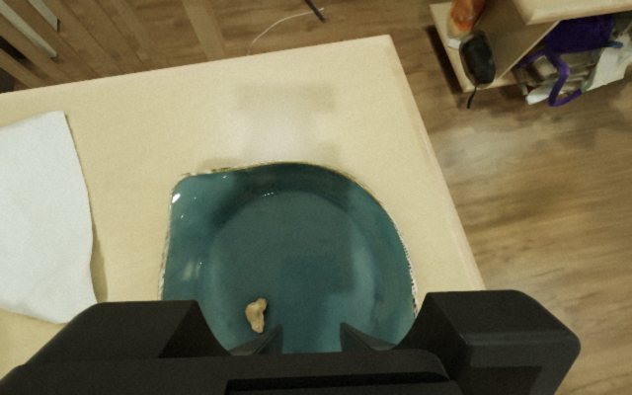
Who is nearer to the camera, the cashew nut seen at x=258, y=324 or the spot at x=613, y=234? The cashew nut seen at x=258, y=324
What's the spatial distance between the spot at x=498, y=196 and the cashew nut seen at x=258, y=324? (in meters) Approximately 1.212 meters
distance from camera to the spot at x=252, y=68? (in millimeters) Approximately 258 millimeters
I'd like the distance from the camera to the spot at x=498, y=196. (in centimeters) Approximately 103.9 centimeters
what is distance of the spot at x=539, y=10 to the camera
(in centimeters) Approximately 74.1 centimeters
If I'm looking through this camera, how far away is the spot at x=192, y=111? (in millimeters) Approximately 243 millimeters
